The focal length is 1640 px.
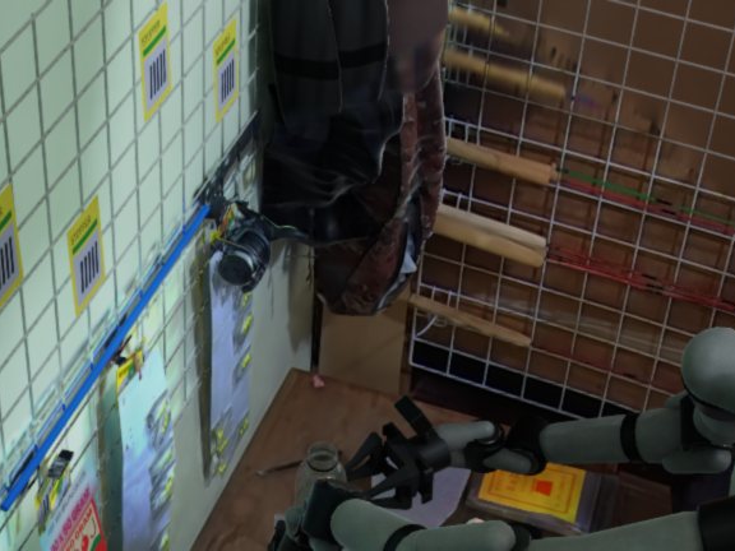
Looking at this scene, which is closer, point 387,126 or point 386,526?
point 386,526

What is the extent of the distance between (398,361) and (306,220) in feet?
1.577

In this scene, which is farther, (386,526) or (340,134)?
(340,134)

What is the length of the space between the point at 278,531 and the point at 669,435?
1.656 ft

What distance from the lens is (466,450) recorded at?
2175 millimetres

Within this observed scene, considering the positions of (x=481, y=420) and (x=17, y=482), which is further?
(x=481, y=420)

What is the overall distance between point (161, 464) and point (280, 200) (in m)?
0.404

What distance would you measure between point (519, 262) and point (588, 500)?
1.138 feet

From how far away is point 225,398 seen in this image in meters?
2.062

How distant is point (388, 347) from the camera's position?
8.113ft

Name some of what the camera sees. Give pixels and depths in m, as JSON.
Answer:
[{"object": "tan rods", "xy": [451, 225], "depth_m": 2.213}, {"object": "hanging bags", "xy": [346, 138], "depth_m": 1.893}, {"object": "black cylinder", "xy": [231, 267], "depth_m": 1.845}]

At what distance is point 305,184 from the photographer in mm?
2004

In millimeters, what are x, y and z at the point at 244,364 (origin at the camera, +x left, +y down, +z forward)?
(157, 113, 2077)

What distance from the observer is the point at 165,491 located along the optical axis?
1842 millimetres

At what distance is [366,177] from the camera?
74.62 inches

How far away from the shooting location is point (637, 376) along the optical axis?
7.481ft

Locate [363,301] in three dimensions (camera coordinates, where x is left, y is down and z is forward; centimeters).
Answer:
(0.6, 3.5, 221.2)

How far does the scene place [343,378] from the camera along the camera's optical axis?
100.62 inches
